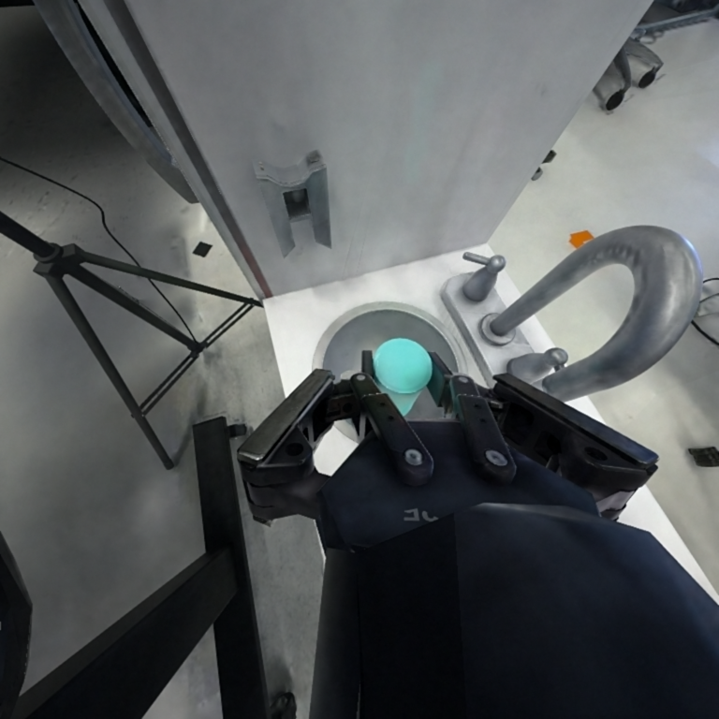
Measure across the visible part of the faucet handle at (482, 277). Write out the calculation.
True size ≈ 5.0 cm
Endpoints: (480, 301), (484, 256)
Apparent size = √((484 − 480)² + (301 − 256)²) = 45 px
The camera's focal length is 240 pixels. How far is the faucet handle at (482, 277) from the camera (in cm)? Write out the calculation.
Depth = focal length × true size ÷ apparent size = 240 × 5.0 ÷ 45 = 26.7 cm
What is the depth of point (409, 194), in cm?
21.4
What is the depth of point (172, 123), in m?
0.131
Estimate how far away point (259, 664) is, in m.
0.431
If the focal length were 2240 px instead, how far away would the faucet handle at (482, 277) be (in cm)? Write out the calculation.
Depth = focal length × true size ÷ apparent size = 2240 × 5.0 ÷ 45 = 248.9 cm
